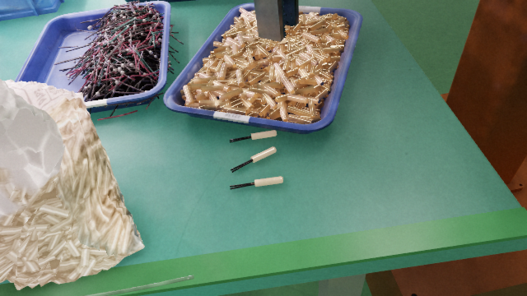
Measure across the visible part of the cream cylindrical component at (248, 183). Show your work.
Actual size ≈ 4.4 cm
Edges: (229, 186), (283, 179)
Apparent size = √((283 - 229)² + (186 - 179)²) = 54 px
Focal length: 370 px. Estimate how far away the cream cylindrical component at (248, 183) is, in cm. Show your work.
Depth = focal length · actual size / apparent size = 370 · 4.4 / 54 = 30.1 cm
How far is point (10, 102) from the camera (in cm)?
17.2
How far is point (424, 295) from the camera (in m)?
0.711
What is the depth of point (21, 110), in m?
0.174
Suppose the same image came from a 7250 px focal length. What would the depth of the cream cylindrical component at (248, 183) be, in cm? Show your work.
Depth = focal length · actual size / apparent size = 7250 · 4.4 / 54 = 590.7 cm
